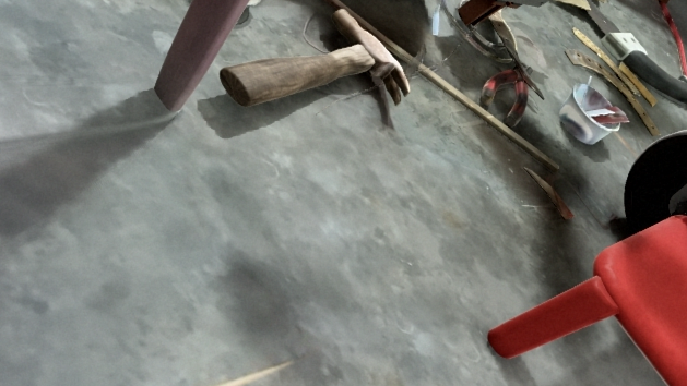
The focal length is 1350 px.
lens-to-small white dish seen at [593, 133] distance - 1.86 meters
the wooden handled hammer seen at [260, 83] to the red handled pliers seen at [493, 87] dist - 0.47 meters
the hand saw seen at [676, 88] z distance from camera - 2.15 meters
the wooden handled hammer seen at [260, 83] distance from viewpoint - 1.40 meters
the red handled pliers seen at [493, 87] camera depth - 1.78 meters
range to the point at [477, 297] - 1.48 meters
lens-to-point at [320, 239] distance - 1.37 meters
